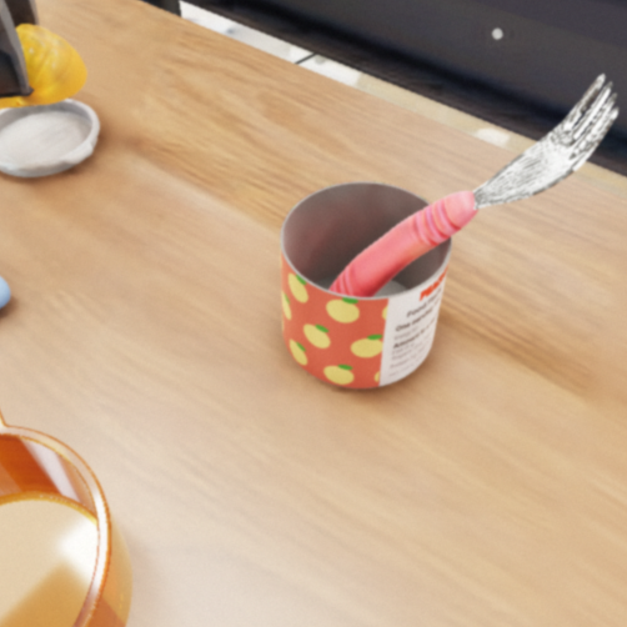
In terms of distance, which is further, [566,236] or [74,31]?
[74,31]

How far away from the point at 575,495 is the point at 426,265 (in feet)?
0.332

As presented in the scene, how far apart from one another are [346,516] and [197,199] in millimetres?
179

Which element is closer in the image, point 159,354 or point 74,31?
point 159,354

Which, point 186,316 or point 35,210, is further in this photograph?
point 35,210

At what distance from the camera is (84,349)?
0.257 metres

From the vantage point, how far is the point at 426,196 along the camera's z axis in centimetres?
31.6

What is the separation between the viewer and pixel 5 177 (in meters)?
0.327

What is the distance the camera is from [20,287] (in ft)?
0.914

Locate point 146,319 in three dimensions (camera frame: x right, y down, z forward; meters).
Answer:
(-0.072, 0.002, 0.267)

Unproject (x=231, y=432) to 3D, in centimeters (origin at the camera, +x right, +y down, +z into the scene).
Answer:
(-3.1, 4.5, 23.3)

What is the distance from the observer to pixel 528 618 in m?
0.193

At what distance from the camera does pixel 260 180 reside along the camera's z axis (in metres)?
0.325

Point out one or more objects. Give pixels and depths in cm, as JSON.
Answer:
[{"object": "yellow orange squash", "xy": [61, 70], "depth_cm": 30.0}, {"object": "fork", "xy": [532, 162], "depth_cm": 19.9}]

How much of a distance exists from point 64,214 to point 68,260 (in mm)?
33

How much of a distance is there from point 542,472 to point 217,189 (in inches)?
8.04

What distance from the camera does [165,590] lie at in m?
0.198

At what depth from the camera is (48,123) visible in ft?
1.167
